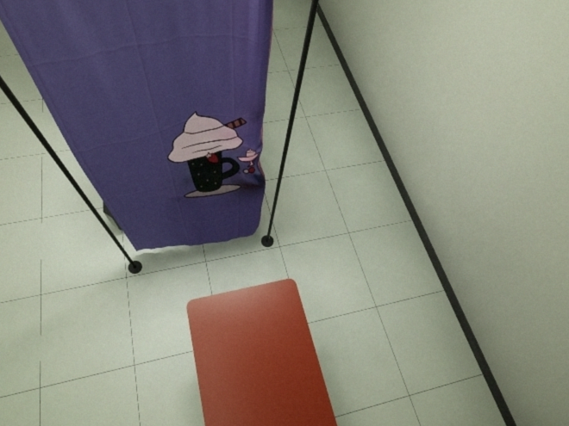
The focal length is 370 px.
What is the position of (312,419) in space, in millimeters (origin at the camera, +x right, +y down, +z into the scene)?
(132, 978, 1711)

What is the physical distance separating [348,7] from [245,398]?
11.549ft

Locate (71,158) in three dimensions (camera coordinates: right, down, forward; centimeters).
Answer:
(-180.1, -45.8, 305.8)

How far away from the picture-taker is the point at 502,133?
2.17 meters

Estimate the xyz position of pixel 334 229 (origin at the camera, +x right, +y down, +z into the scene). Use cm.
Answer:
(40.4, 13.8, 304.3)

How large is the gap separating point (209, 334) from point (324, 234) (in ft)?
4.72

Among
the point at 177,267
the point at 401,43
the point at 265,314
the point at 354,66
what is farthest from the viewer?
the point at 354,66

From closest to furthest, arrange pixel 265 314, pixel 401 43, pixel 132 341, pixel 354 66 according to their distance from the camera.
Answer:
pixel 265 314 → pixel 132 341 → pixel 401 43 → pixel 354 66

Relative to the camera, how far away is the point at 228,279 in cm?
273.5

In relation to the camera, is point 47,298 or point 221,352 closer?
point 221,352

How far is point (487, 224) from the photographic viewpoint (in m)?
2.39

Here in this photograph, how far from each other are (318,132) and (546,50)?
189.7 centimetres

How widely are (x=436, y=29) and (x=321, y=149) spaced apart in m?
1.27

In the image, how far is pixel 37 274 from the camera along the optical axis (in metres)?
2.57

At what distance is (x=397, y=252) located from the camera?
3014 millimetres

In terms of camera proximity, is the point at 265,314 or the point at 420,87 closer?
the point at 265,314

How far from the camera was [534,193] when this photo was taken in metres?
2.03

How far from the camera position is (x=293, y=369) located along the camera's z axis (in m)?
1.80

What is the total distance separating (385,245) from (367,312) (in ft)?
1.94

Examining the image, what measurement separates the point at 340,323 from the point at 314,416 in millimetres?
1016

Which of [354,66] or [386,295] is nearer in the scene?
[386,295]

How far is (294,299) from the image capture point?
6.476 ft

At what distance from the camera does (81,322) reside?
2.46 m
